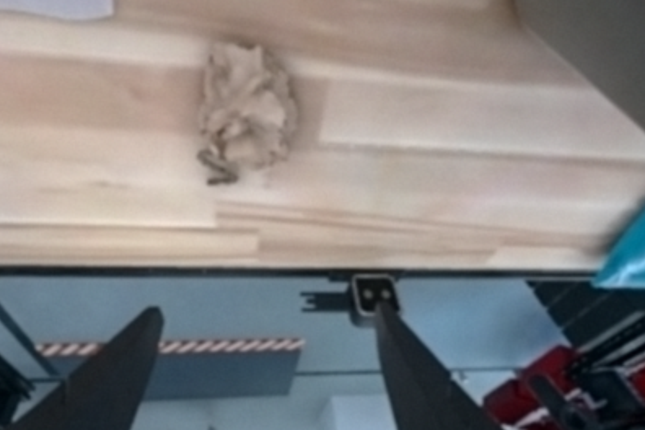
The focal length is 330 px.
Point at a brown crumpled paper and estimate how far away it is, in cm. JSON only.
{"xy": [254, 101], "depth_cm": 17.3}
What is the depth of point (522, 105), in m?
0.23
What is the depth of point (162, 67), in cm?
19.3
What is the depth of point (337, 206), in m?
0.28
